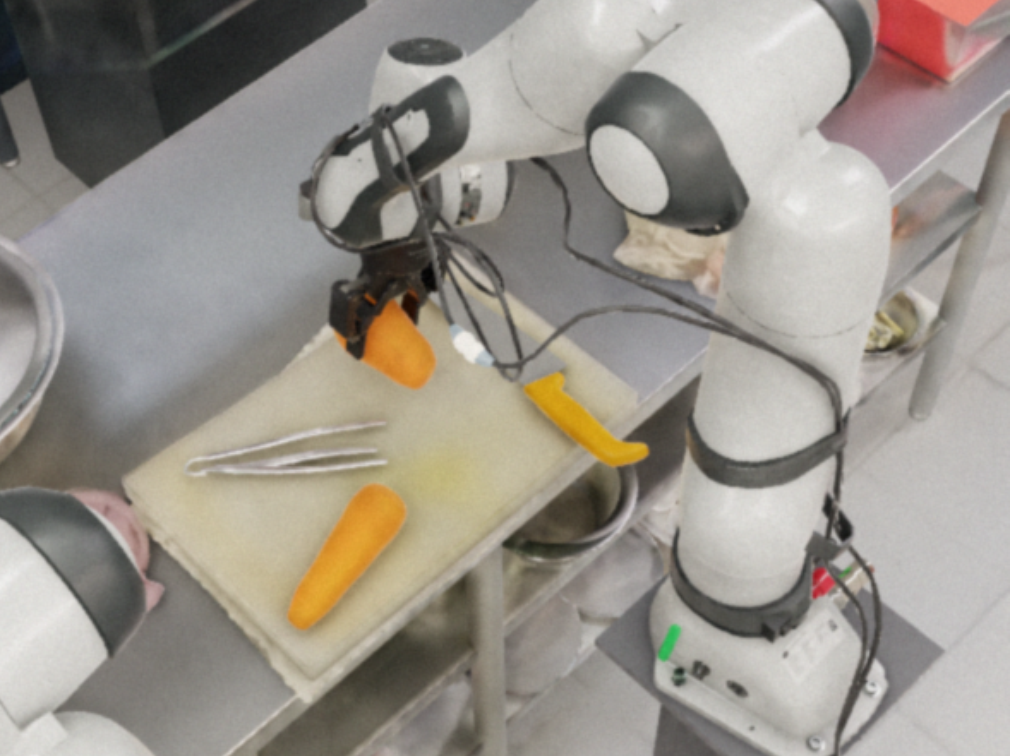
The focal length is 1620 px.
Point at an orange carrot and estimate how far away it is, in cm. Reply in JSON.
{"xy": [381, 516], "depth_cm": 157.4}
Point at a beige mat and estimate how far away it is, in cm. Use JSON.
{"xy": [264, 643], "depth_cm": 159.6}
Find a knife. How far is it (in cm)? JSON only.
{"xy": [551, 402], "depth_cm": 167.8}
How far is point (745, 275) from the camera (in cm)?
110.7
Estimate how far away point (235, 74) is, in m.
2.742
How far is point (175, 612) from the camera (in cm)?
162.9
